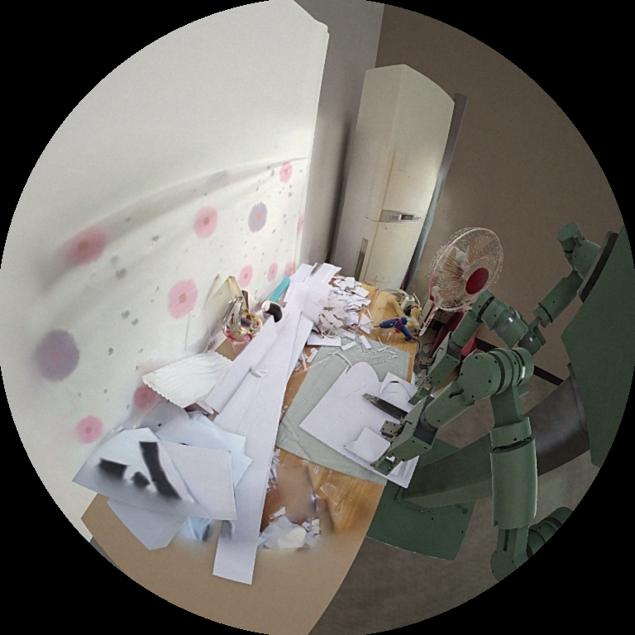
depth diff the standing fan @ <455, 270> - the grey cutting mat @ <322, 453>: 12.9 in
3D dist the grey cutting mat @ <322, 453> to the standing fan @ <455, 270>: 32.5 in
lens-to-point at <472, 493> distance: 14.2 in
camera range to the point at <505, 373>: 7.2 in
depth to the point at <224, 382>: 19.1 in
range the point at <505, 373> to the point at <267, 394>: 20.0 in
